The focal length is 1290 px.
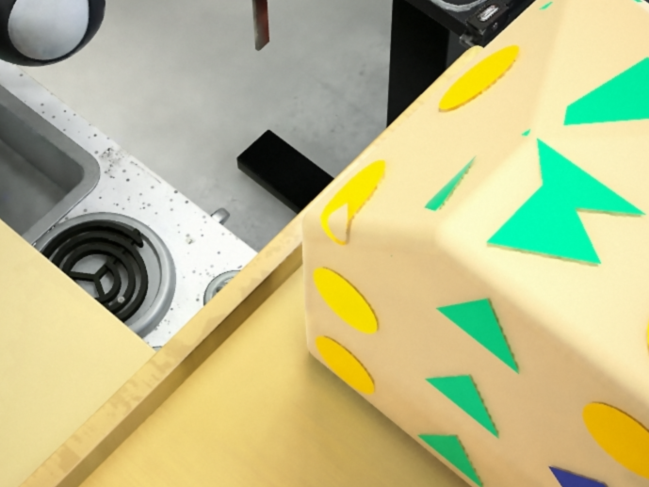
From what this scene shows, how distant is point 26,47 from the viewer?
3.159 ft

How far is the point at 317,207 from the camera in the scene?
19.44 inches

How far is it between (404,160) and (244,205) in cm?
134.1

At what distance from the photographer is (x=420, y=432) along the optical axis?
55.5 centimetres

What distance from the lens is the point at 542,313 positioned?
15.98 inches

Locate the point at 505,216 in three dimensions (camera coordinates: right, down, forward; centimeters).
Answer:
(5.9, -0.9, 42.2)

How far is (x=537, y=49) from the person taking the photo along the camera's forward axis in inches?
19.67

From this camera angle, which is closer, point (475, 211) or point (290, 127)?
point (475, 211)

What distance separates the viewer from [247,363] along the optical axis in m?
0.594

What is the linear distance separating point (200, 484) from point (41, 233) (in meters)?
0.617

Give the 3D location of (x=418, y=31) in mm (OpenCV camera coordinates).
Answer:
(93, -209, 1274)

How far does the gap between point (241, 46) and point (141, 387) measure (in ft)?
4.707

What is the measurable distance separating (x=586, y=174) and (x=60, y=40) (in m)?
0.625

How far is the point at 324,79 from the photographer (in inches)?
75.70

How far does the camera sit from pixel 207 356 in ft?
1.953

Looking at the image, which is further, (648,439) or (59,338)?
(59,338)

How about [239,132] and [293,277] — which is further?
[239,132]
